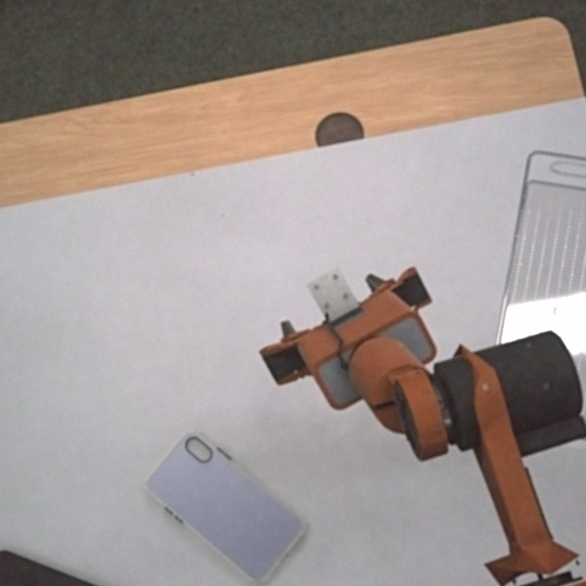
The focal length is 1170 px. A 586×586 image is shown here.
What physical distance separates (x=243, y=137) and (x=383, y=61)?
168mm

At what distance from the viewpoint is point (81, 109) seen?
4.110ft

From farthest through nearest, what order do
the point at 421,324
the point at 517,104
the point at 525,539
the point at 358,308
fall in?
the point at 517,104 > the point at 358,308 > the point at 421,324 > the point at 525,539

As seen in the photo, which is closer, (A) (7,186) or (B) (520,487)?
(B) (520,487)

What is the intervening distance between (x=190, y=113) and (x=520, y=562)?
28.72 inches

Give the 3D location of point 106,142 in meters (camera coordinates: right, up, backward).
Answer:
(-0.198, 0.160, -1.239)

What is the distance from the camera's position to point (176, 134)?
1232 millimetres

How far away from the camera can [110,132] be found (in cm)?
124.2

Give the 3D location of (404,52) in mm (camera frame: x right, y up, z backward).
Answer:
(117, 253, -1227)

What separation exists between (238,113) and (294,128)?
0.06m

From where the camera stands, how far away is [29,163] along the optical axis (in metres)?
1.24

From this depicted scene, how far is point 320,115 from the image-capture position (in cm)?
121.9

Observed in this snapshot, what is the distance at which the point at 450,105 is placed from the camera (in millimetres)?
1205

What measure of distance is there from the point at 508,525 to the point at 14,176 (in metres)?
0.76

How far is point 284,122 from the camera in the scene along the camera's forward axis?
4.008ft

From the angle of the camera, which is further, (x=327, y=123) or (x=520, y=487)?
(x=327, y=123)

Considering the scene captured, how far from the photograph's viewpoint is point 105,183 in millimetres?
1227

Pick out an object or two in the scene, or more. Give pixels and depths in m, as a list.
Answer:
- translucent lavender phone case (210, 489): 1.103 m
